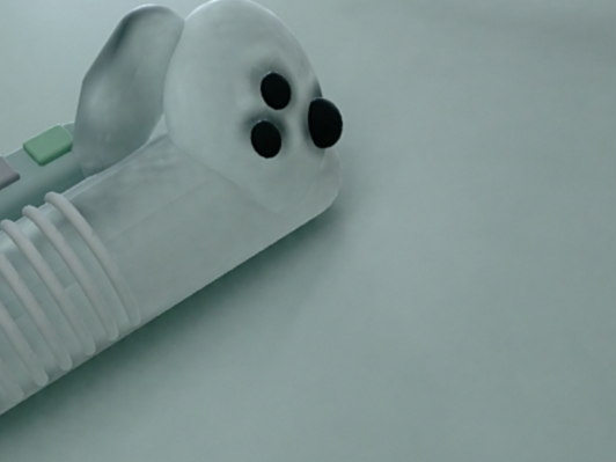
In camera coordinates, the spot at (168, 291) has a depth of 16.7 cm.
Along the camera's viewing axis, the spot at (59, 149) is 16.9 cm out.
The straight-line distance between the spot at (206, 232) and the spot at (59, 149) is 4.1 cm.
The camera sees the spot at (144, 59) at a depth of 16.7 cm.
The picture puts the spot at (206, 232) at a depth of 16.7 cm.
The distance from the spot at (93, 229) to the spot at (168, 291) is 2.3 cm.
